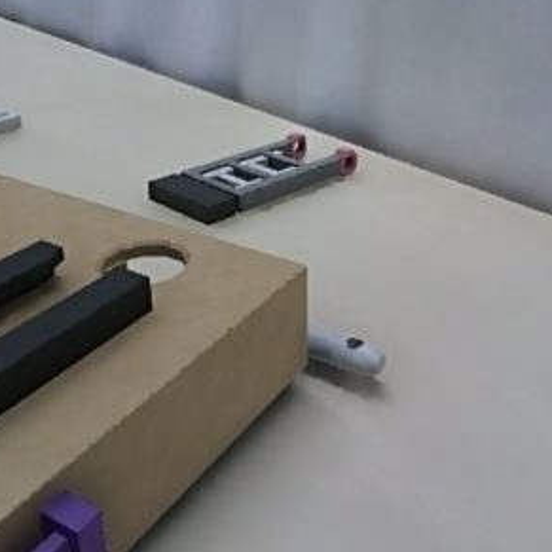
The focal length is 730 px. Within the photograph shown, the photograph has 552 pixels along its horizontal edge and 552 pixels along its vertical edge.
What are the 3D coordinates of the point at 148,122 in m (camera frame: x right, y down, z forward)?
(-0.069, -0.085, 0.402)

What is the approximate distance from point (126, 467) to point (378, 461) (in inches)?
2.30

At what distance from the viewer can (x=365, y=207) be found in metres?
0.30

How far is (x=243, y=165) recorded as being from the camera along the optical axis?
312 millimetres

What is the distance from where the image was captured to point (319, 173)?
31.4cm

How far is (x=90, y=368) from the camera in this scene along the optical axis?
0.470 feet

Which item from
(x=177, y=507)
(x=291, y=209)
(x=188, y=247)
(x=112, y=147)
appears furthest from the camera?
(x=112, y=147)

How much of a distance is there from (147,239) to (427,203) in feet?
0.49

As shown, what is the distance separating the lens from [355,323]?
21.9 centimetres

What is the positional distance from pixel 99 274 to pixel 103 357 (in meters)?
0.03

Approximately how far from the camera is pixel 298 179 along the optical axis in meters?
0.30

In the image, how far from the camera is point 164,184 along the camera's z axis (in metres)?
0.29

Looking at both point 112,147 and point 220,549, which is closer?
point 220,549

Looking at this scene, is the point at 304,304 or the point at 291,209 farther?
the point at 291,209

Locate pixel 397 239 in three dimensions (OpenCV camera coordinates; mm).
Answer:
(45, -14, 270)

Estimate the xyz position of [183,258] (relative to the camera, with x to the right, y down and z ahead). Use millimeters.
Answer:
(-22, -5, 182)

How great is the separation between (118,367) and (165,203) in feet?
0.52

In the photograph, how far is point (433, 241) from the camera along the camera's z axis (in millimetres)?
269

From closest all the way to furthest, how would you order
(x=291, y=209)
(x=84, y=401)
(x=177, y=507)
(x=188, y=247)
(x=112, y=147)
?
(x=84, y=401) → (x=177, y=507) → (x=188, y=247) → (x=291, y=209) → (x=112, y=147)

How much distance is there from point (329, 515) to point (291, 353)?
0.04 m

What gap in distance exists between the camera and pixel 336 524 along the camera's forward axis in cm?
15.4

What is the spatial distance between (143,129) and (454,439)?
26.7 cm
